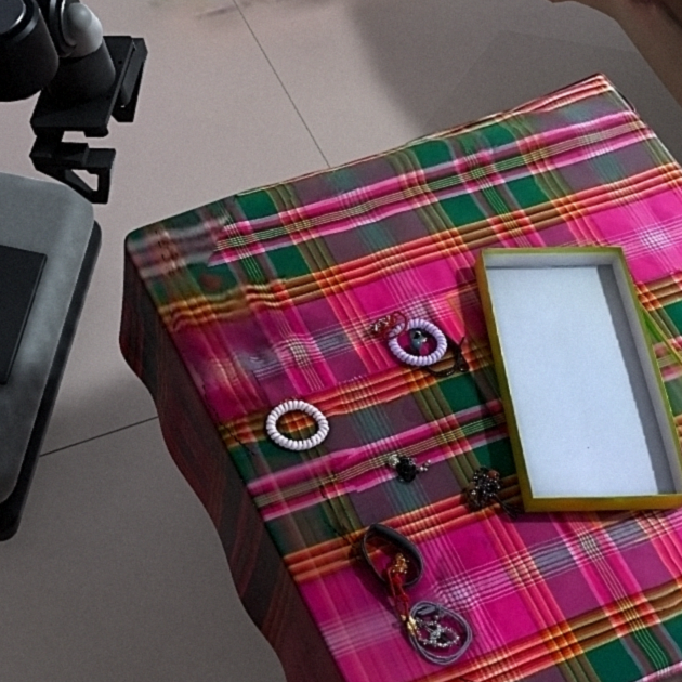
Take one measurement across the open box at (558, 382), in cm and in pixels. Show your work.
Actual size ≈ 16.5 cm
Edge pixels: (501, 395), (657, 362)
Size in pixels = √((657 − 501)² + (395 − 362)²) = 159 px
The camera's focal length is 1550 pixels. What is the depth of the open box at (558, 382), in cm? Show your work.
Distance = focal length × actual size ÷ size in pixels = 1550 × 16.5 ÷ 159 = 160.8 cm
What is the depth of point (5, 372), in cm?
192.5
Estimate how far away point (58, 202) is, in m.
2.09
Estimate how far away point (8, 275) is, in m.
2.01
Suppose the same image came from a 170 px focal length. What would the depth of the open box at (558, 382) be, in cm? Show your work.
Distance = focal length × actual size ÷ size in pixels = 170 × 16.5 ÷ 159 = 17.6 cm
